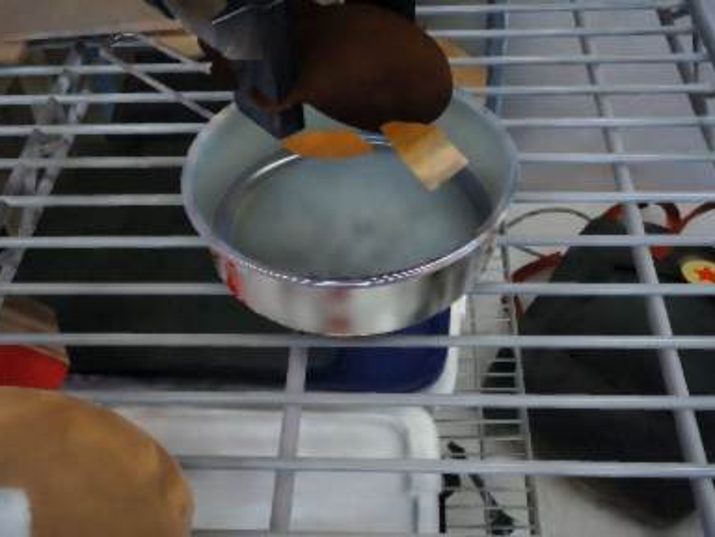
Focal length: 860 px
**How much farther into the scene does the spot at column 695, row 275 lie than the spot at column 54, row 366?**
Roughly 55.8 cm.

**Say which is more distant from the camera: the spot at column 412, row 439 or the spot at column 75, row 411.**
The spot at column 412, row 439.

**Between the spot at column 54, row 366 and the spot at column 267, row 28, what's the distance?**
Roughly 31.6 cm.

**What's the camera depth reading for the spot at column 326, row 79?**
Roughly 20.6 cm.

**So how far away from us is the spot at column 632, row 220 in this picture?**
Roughly 27.7 cm.

**From the camera, how far is the spot at column 267, row 28?**
Roughly 19.5 cm.

**Roughly how far is the spot at column 632, row 220 from the spot at column 326, row 79 in the actual scene?**
Roughly 12.3 cm.

**How far does the spot at column 412, row 439 sit from the spot at column 695, row 275?**
Roughly 48.7 cm.

